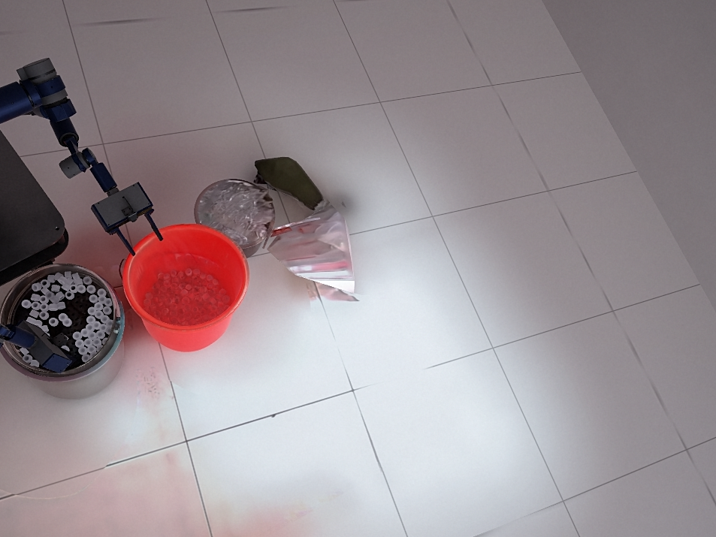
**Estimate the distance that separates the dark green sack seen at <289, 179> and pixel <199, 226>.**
0.51 meters

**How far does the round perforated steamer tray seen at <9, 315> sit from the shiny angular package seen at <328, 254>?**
1.07 meters

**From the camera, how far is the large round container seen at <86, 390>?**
2.08 meters

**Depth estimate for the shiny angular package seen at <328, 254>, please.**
2.48 meters

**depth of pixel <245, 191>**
2.44 meters

